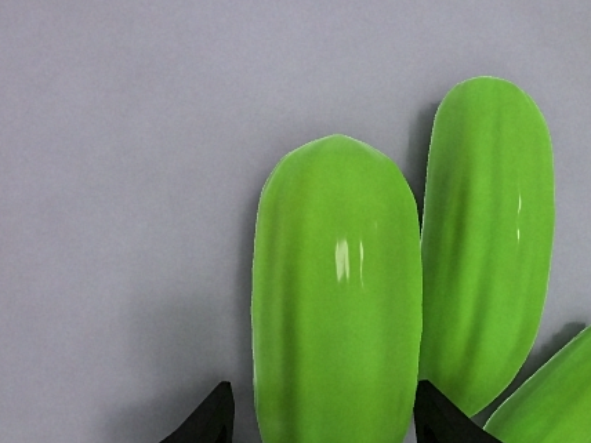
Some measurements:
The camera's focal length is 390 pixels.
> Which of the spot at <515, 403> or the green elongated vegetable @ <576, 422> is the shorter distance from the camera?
The green elongated vegetable @ <576, 422>
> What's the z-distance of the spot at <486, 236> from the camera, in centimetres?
10.6 centimetres
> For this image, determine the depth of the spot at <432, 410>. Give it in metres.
0.099 metres
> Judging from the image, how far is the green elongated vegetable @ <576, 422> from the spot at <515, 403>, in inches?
1.2 inches
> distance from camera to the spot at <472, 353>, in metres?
0.105 metres
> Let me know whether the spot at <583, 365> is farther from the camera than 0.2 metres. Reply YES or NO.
NO
